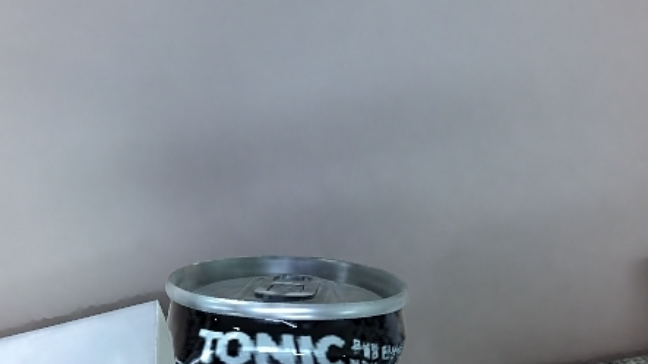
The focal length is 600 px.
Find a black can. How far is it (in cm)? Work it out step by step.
Location: (259, 323)
Opposite edges: (174, 359), (400, 359)
Apparent size = 400 - 174 = 226 px
Physical size ~ 4.3 cm
Depth = focal length * physical size / apparent size = 600 * 4.3 / 226 = 11.4 cm
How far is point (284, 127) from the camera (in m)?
0.298
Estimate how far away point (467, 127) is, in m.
0.291
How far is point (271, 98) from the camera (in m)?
0.297
